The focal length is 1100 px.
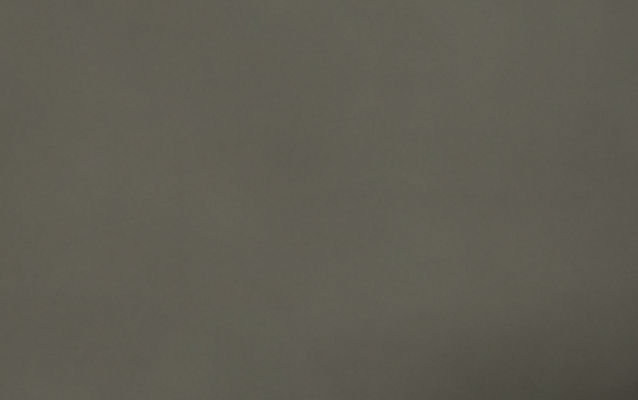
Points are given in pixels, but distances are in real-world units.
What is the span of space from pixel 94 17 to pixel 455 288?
191mm

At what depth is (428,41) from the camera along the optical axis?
0.438 meters

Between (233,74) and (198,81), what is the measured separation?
15mm

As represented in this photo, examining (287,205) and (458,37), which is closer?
(458,37)

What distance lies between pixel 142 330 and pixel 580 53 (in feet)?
0.750

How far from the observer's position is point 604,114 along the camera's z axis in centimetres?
44.6

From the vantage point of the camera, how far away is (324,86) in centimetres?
44.8

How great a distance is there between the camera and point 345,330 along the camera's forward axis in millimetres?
496

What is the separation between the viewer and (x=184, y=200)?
474mm

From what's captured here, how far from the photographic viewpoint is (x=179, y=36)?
443mm

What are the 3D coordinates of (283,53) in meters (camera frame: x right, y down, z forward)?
(-0.014, -0.059, 0.444)

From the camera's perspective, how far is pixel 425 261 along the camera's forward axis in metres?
0.479

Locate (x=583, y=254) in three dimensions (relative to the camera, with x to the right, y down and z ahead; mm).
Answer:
(115, 23, 473)

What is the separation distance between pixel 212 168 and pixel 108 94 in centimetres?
5.2

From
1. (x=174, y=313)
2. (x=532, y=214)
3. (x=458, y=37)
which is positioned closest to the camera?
(x=458, y=37)

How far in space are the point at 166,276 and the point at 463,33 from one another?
0.169m

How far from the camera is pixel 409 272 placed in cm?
48.2

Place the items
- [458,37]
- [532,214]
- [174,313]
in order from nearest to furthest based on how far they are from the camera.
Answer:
1. [458,37]
2. [532,214]
3. [174,313]

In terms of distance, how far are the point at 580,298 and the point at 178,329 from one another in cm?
18.0

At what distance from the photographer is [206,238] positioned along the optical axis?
1.577 ft

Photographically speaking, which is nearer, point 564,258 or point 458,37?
point 458,37

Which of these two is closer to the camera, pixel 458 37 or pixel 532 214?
pixel 458 37

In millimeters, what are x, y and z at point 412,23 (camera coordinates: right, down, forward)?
(37, -70, 435)
